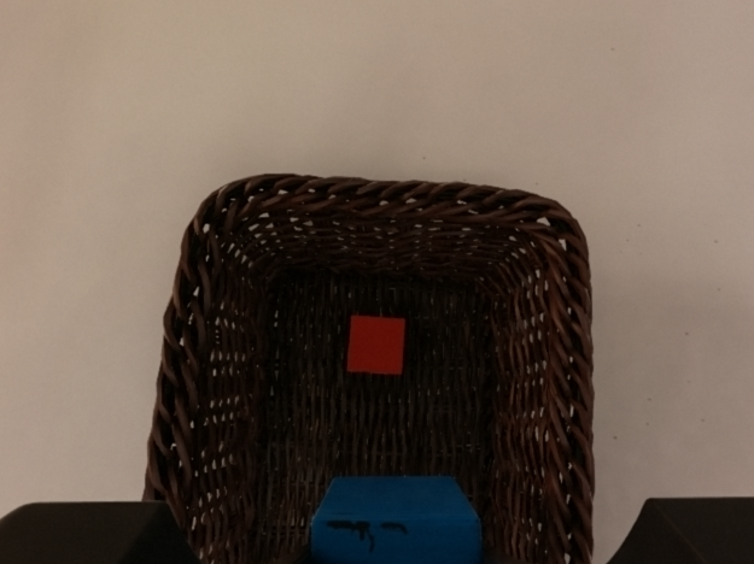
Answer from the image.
**How far ahead, along the approach direction, is the small red block near column 384, row 342 from the gripper fingers? (Unit: centimetres) Tell me briefly.**
Looks like 8.1 cm.

**How far back from the lens is the dark brown woven basket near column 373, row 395? (Unit: centimetres) Tell me briefly.**
Close to 22.8 cm.

**Does the direction the gripper faces take it within 2 cm of the dark brown woven basket?**
Yes.

**How far to the side of the end effector does the small red block near column 384, row 342 lie? (Unit: centimetres) Tell me briefly.**
0.3 cm to the left, more or less.

